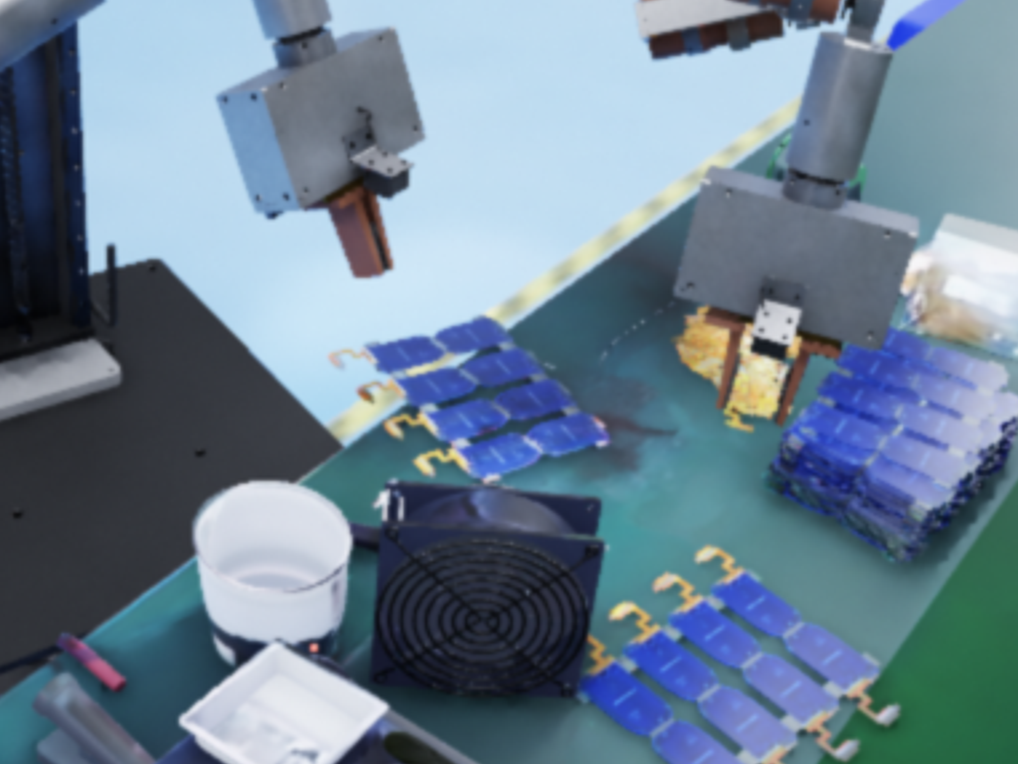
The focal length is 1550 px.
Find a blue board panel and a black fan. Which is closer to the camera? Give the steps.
Blue board panel: pixel (883, 372), depth: about 110.7 cm
Black fan: pixel (444, 573), depth: about 83.3 cm
Depths: 83.3 < 110.7
Answer: black fan
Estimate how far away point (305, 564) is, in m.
0.912
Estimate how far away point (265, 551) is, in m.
0.908
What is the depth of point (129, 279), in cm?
181.4
